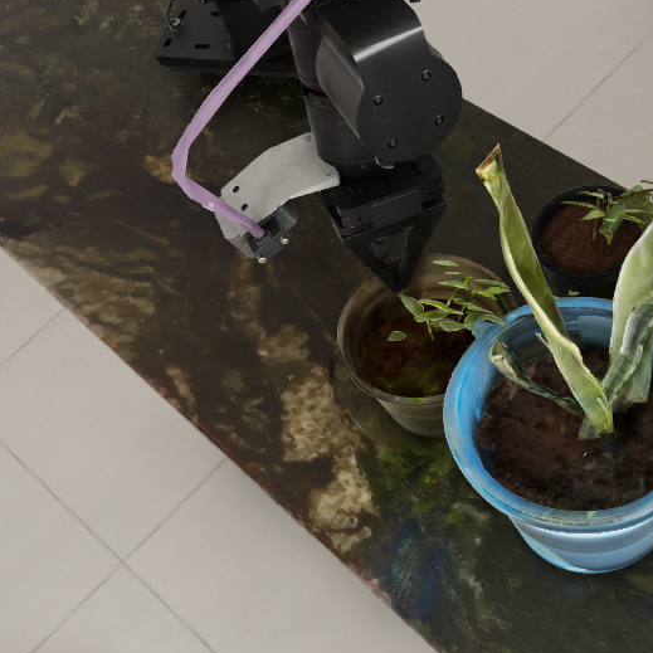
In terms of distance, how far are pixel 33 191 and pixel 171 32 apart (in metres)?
0.18

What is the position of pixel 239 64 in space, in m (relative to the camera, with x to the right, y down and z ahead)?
(-0.037, -0.114, 0.488)

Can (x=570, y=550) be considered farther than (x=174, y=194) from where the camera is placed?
No

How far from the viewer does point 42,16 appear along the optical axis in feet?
3.63

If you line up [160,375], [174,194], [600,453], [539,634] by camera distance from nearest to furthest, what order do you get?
[600,453]
[539,634]
[160,375]
[174,194]

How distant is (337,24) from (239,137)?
41.7cm

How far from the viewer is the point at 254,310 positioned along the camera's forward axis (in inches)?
32.38

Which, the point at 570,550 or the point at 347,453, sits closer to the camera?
the point at 570,550

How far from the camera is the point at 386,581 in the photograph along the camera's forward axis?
2.185 ft

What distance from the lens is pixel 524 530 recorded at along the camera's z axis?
59.4 centimetres

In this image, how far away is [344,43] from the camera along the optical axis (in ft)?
1.69

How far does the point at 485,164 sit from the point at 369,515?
1.076 feet

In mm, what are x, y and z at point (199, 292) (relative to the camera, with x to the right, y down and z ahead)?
(-98, -25, 848)

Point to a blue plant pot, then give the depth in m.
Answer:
(614, 428), 0.585 m

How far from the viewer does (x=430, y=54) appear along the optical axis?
0.52m

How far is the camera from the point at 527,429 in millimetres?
601

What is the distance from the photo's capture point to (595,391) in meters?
0.51

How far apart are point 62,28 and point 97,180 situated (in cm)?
21.8
